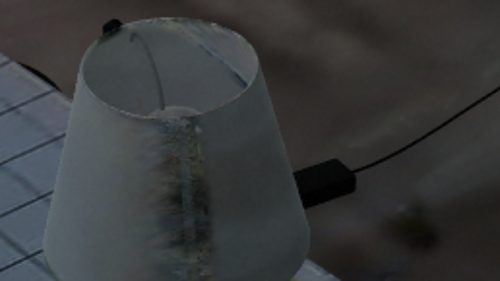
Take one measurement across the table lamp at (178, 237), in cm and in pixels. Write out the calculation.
Physical size ≈ 20.9 cm
Endpoints: (50, 210), (302, 263)
Apparent size = √((302 - 50)² + (263 - 210)²) = 258 px
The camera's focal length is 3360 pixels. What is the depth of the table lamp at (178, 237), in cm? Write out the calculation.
Distance = focal length × physical size / apparent size = 3360 × 20.9 / 258 = 272.2 cm
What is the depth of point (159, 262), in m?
2.663
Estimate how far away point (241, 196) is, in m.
2.655
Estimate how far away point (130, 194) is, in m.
2.643
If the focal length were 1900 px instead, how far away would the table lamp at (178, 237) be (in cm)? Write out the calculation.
Distance = focal length × physical size / apparent size = 1900 × 20.9 / 258 = 153.9 cm
